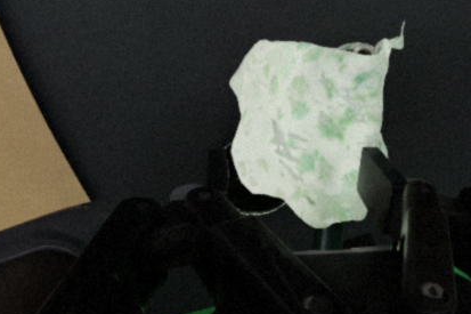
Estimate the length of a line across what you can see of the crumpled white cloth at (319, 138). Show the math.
True size ≈ 11.1 cm
Opposite edges: (316, 44), (322, 228)
Apparent size = √((322 − 316)² + (228 − 44)²) = 184 px
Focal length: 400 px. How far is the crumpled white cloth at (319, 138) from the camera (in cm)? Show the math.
Distance = focal length × true size ÷ apparent size = 400 × 11.1 ÷ 184 = 24.1 cm
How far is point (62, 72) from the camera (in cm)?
37.8
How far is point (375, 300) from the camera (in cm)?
7.9
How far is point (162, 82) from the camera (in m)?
0.39
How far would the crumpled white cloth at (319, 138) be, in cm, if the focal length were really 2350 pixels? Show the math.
Distance = focal length × true size ÷ apparent size = 2350 × 11.1 ÷ 184 = 141.8 cm
